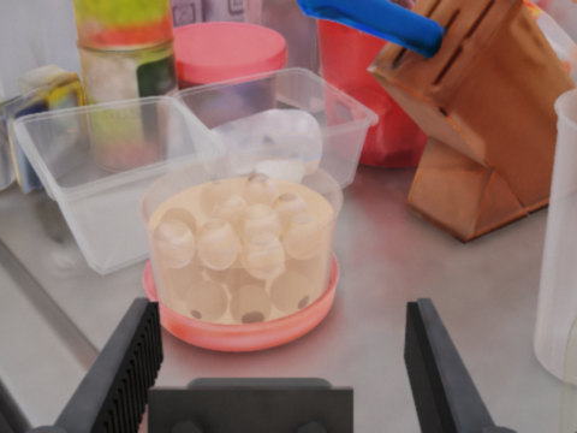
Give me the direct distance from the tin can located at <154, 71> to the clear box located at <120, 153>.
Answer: About 76 millimetres.
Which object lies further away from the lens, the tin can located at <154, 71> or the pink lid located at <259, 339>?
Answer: The tin can.
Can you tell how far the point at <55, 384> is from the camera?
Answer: About 393 millimetres.
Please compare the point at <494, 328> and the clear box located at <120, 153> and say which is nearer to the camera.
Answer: The point at <494, 328>.
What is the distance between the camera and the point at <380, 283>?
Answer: About 494 millimetres.
